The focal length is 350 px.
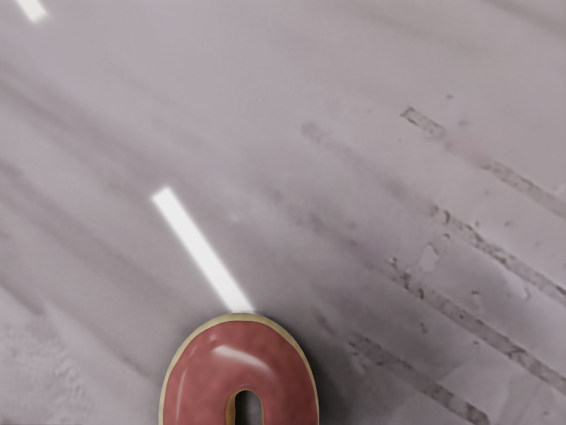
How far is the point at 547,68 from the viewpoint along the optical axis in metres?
0.228

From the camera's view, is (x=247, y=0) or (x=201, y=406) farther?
(x=247, y=0)

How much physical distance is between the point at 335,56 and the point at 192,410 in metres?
0.223

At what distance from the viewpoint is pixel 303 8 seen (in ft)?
0.767

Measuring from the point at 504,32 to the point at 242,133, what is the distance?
185 mm

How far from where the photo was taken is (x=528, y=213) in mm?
217

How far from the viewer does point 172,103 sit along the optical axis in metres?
0.227

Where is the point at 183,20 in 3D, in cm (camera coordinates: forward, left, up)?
(23.3, 6.6, 12.7)

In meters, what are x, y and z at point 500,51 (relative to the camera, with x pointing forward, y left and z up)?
(0.229, -0.142, 0.105)

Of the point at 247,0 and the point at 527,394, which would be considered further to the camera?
the point at 247,0

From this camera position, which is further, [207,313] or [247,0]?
[247,0]

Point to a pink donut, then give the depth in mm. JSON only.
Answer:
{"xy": [225, 367], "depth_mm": 179}

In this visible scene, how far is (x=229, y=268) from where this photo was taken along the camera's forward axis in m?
0.214

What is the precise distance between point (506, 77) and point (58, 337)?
0.323 meters

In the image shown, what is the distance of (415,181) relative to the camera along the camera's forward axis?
0.721ft

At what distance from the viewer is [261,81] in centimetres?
22.8

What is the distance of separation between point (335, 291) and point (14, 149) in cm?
22.1

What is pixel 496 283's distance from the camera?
212mm
